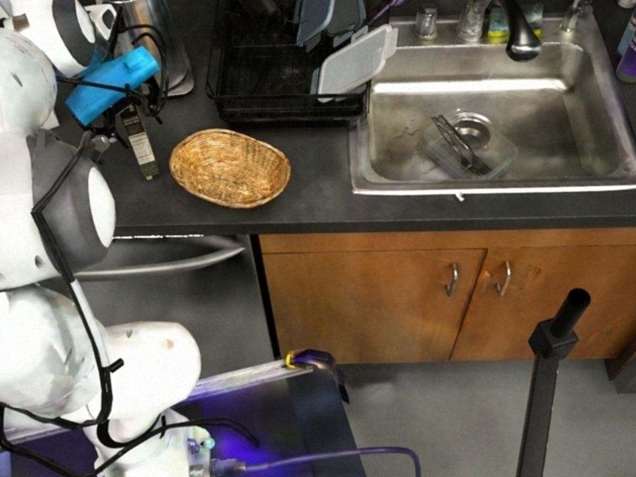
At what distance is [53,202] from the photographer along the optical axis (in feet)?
1.70

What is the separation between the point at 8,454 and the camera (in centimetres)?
113.1

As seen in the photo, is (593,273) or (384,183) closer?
(384,183)

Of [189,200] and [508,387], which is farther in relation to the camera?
[508,387]

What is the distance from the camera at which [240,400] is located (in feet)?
3.81

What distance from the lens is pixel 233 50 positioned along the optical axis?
147.9 centimetres

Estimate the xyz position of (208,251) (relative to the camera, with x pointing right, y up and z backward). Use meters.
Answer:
(-0.214, -0.026, -1.341)

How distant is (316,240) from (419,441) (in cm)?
82.5

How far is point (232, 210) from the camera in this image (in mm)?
1275

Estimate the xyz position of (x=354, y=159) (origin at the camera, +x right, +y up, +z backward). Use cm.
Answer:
(7.0, 15.1, -132.5)

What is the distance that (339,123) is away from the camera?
4.402 ft

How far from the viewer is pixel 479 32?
4.899ft

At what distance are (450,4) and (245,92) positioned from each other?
0.53 m

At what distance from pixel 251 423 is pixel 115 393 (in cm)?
39.2

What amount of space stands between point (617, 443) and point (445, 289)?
778mm

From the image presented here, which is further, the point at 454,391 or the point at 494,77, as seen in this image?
the point at 454,391

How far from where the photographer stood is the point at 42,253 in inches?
20.78
